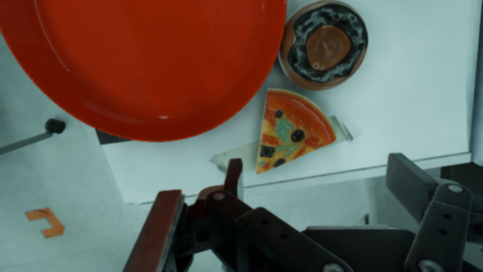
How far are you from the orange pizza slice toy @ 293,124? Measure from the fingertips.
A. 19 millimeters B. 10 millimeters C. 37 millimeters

C.

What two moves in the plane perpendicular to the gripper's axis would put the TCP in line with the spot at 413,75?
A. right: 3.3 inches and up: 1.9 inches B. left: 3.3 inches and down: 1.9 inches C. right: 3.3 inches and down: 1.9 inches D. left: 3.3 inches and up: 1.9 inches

A.

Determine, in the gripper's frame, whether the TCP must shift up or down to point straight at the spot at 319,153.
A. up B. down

B.

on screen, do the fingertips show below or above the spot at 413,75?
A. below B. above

A.

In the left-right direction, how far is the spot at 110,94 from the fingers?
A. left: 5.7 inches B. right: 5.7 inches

A.

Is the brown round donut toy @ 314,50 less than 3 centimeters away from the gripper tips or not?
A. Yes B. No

B.

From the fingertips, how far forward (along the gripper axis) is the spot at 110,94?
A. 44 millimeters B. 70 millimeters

A.

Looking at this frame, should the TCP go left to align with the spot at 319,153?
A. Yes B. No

B.

